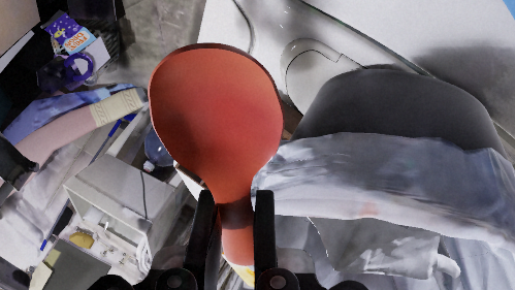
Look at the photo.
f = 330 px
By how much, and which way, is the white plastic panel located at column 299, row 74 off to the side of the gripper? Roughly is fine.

Right 0.06 metres.

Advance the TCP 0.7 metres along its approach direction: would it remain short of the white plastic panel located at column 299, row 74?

No.

